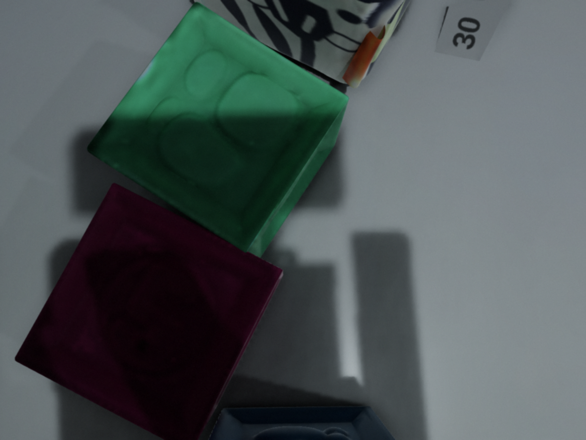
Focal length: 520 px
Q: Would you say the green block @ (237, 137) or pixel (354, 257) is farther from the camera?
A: It would be pixel (354, 257).
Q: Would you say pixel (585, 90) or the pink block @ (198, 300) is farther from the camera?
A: It would be pixel (585, 90).
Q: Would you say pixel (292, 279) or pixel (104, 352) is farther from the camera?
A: It would be pixel (292, 279).
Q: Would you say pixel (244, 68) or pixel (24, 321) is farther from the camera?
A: It would be pixel (24, 321).
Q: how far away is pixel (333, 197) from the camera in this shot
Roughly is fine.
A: I'd estimate 20 centimeters.
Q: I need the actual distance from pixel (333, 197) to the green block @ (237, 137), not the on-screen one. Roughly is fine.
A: About 6 centimeters apart.
